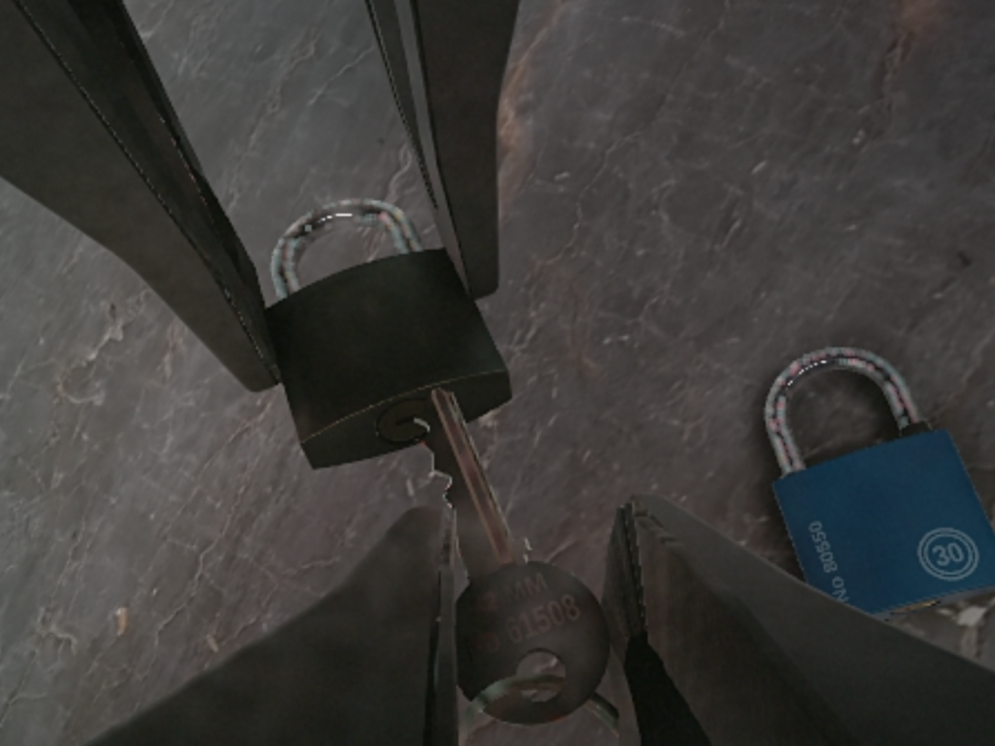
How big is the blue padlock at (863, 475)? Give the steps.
Physical size: about 6.2 cm
Endpoints: (808, 354), (924, 609)
Size in the image = sqrt((924 - 808)^2 + (609 - 354)^2) = 280 px
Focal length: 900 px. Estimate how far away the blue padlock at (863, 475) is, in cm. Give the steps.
Distance from the camera = focal length * physical size / size in the image = 900 * 6.2 / 280 = 19.9 cm
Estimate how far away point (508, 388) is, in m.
0.13
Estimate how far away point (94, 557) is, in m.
0.31
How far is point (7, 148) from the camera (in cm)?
9.1
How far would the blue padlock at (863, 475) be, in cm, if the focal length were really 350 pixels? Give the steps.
Distance from the camera = focal length * physical size / size in the image = 350 * 6.2 / 280 = 7.8 cm
